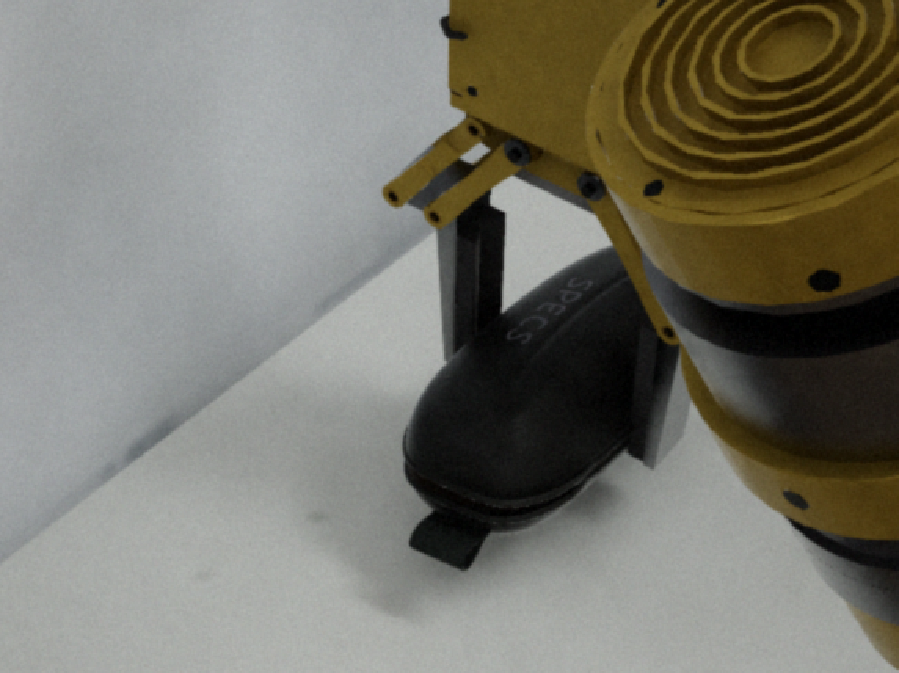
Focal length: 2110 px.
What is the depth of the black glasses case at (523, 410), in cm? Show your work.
Physical span ≈ 7.1 cm
Edges: (467, 342), (586, 487)
Span in pixels = √((586 - 467)² + (487 - 342)²) = 188 px
Depth = focal length · physical span / span in pixels = 2110 · 7.1 / 188 = 79.7 cm
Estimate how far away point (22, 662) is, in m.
0.737
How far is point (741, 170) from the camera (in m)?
0.331
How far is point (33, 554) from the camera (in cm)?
78.3
